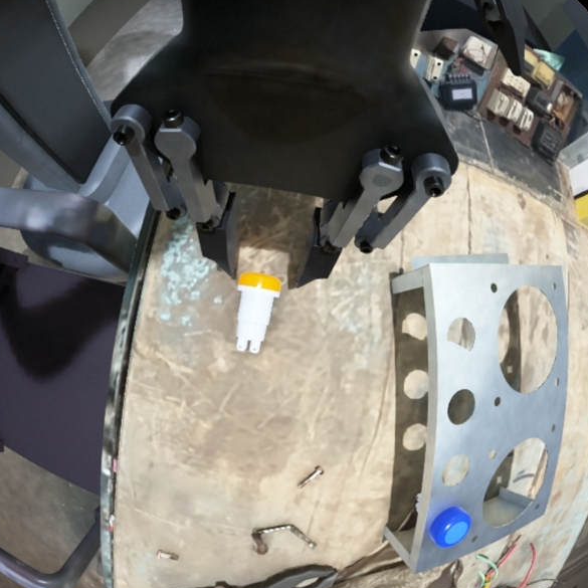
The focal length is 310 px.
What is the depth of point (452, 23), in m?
0.74
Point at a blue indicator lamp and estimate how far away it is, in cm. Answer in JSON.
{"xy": [449, 536], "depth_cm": 12.3}
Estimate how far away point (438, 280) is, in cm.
14.7
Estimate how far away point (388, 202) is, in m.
0.21
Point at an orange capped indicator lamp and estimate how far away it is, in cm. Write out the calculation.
Position in the image: (259, 287)
Edges: (248, 339), (261, 273)
Size in the image = sqrt((261 - 248)^2 + (339 - 273)^2) = 67 px
True size: about 4.1 cm
Distance = focal length * true size / size in the image = 310 * 4.1 / 67 = 19.0 cm
